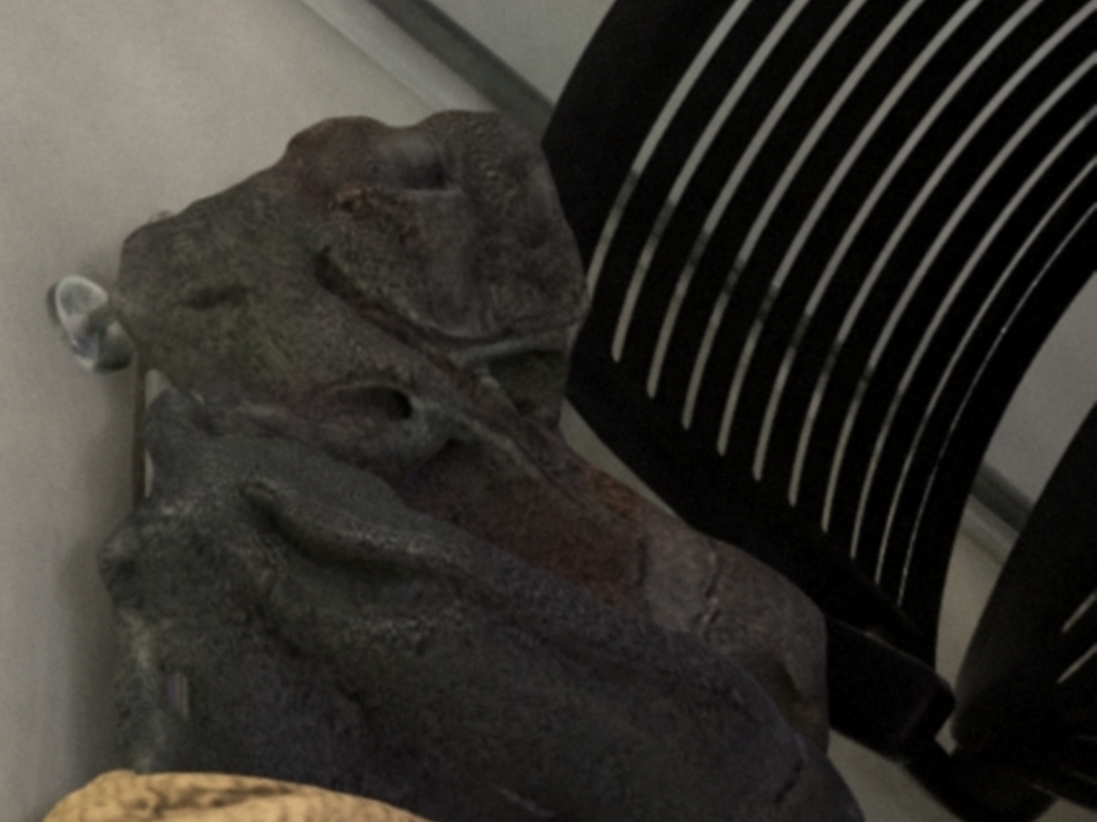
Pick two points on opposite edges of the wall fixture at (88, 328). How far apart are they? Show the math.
True span ≈ 5.5 cm
Endpoints: (62, 277), (113, 375)
Apparent span = √((113 − 62)² + (375 − 277)²) = 110 px
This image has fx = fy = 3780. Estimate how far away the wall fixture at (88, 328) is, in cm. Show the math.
Distance from the camera = focal length × true span / apparent span = 3780 × 5.5 / 110 = 189.0 cm
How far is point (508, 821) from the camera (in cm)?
171.5
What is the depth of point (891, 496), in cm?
213.3
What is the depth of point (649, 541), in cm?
188.1
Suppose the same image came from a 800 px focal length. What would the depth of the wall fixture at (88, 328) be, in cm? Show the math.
Distance from the camera = focal length × true span / apparent span = 800 × 5.5 / 110 = 40.0 cm
